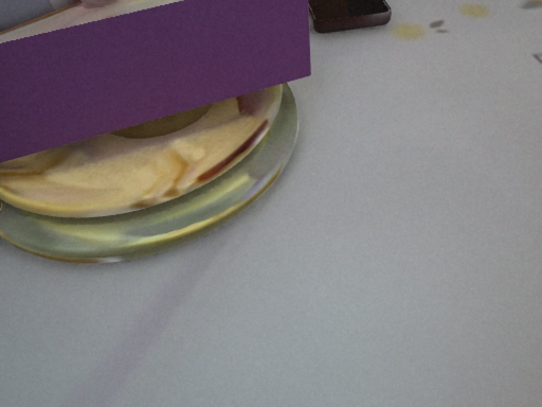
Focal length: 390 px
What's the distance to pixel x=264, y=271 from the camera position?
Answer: Approx. 214 millimetres.
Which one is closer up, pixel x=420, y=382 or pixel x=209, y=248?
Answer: Pixel x=420, y=382.
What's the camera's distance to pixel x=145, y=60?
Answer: Approx. 226 millimetres.
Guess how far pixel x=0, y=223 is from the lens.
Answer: Approx. 242 millimetres.
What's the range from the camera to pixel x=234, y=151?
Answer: Approx. 256 millimetres.
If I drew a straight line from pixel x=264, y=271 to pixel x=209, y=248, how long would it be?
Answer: Approx. 37 millimetres.
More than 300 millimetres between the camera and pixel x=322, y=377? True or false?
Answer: False.
